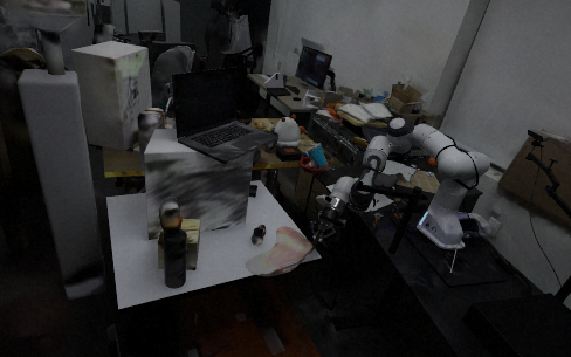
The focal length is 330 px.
- How much is the distance from the laptop at (215,89) to the blue cup at (320,163)? Report lengths in cm. No need to be exact.
- 77 centimeters
- In this photo, does the blue cup at (320,163) lie less than 290 centimeters from the point the shot was taken from?
- yes
- Along the viewing direction, how far away is the point at (480,343)? Report lengths in cm. No need to be exact.
- 108 centimeters
- how far away is the tall flask at (176,241) from the pink cloth at (284,256)
Report lengths in cm. No need to be exact.
- 51 centimeters
